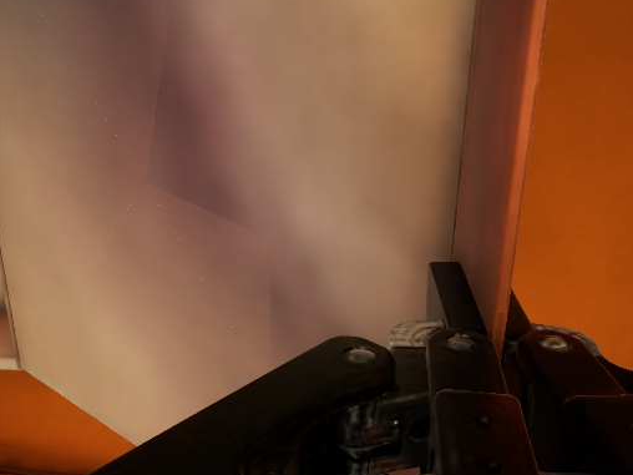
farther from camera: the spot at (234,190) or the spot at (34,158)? The spot at (34,158)
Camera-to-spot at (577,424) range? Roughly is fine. 0.10 metres
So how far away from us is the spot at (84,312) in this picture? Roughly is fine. 0.30 metres
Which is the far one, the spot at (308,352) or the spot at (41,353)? The spot at (41,353)
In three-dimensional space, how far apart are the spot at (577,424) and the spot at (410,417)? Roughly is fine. 0.03 metres
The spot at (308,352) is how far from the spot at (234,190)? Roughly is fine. 0.11 metres
